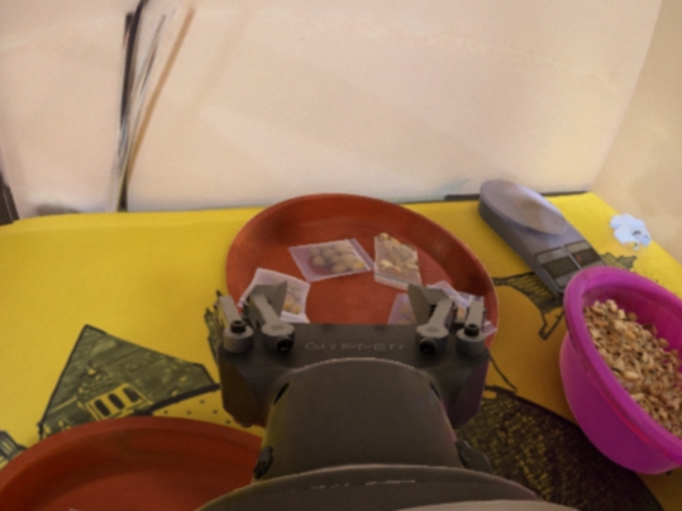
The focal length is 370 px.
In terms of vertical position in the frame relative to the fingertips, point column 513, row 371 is further down.
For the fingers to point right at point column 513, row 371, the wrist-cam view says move down.
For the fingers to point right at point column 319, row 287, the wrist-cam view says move down.
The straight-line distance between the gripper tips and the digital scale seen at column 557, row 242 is 0.372 m.
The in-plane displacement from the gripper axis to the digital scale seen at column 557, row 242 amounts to 0.298 m right and 0.021 m down.
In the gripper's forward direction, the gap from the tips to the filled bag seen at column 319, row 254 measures 0.119 m.
